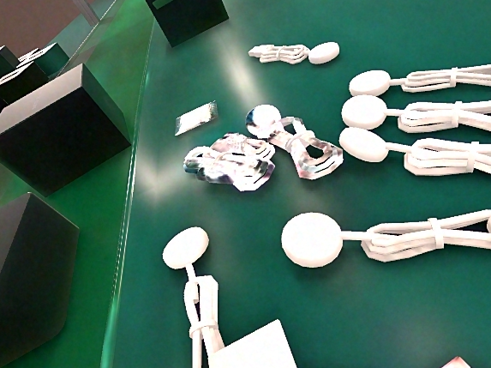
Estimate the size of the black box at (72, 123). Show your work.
Actual size ≈ 13.7 cm
Edge pixels: (4, 165), (112, 99)
Apparent size = sqrt((112 - 4)^2 + (165 - 99)^2) = 127 px
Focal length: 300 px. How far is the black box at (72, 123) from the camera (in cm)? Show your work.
Distance from the camera = focal length * actual size / apparent size = 300 * 13.7 / 127 = 32.4 cm
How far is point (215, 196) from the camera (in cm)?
20.4
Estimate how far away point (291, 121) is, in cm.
21.4
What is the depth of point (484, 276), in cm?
11.4
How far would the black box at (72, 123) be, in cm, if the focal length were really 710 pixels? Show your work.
Distance from the camera = focal length * actual size / apparent size = 710 * 13.7 / 127 = 76.6 cm
